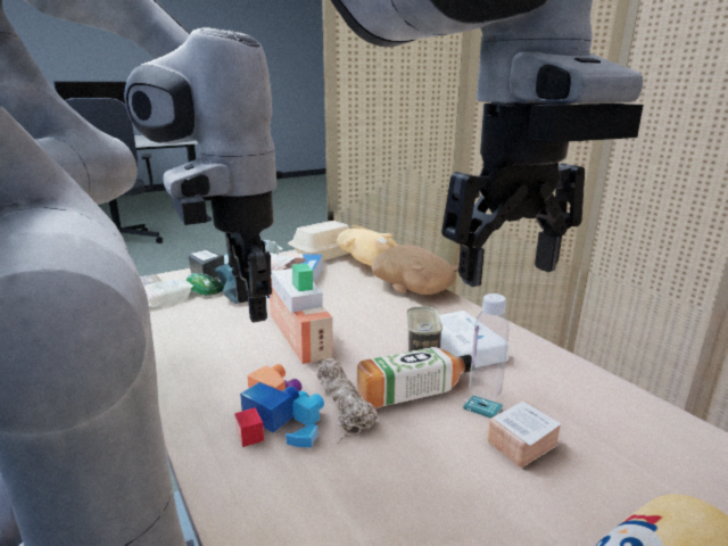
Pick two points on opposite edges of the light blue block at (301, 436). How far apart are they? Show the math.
Actual size ≈ 4.3 cm
Opposite edges: (285, 436), (317, 436)
Size in pixels = 317 - 285 = 32 px
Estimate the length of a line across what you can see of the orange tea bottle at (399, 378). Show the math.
Actual size ≈ 18.1 cm
Opposite edges: (357, 386), (465, 366)
Size in pixels = √((465 - 357)² + (386 - 366)²) = 110 px
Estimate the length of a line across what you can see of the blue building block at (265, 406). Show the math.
Actual size ≈ 7.6 cm
Opposite edges: (241, 404), (292, 410)
Size in pixels = √((292 - 241)² + (410 - 404)²) = 51 px
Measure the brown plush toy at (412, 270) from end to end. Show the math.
Actual size ≈ 18.7 cm
Opposite edges: (378, 253), (446, 287)
Size in pixels = √((446 - 378)² + (287 - 253)²) = 76 px
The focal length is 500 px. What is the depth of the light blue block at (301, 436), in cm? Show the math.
Distance from the camera = focal length × actual size / size in pixels = 500 × 4.3 / 32 = 67.2 cm
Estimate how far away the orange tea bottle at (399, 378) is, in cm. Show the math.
Distance from the camera = focal length × actual size / size in pixels = 500 × 18.1 / 110 = 82.3 cm
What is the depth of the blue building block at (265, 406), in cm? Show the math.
Distance from the camera = focal length × actual size / size in pixels = 500 × 7.6 / 51 = 74.5 cm
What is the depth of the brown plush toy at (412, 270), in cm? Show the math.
Distance from the camera = focal length × actual size / size in pixels = 500 × 18.7 / 76 = 123.0 cm
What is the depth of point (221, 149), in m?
0.567
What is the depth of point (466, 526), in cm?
57.0
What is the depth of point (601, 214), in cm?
170.4
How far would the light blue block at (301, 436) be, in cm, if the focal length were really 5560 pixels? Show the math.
Distance from the camera = focal length × actual size / size in pixels = 5560 × 4.3 / 32 = 747.1 cm
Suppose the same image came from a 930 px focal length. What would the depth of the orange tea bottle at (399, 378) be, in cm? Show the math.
Distance from the camera = focal length × actual size / size in pixels = 930 × 18.1 / 110 = 153.0 cm
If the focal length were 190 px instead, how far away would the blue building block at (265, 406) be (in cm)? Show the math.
Distance from the camera = focal length × actual size / size in pixels = 190 × 7.6 / 51 = 28.3 cm
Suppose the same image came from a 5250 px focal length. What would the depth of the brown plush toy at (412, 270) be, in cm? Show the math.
Distance from the camera = focal length × actual size / size in pixels = 5250 × 18.7 / 76 = 1291.8 cm
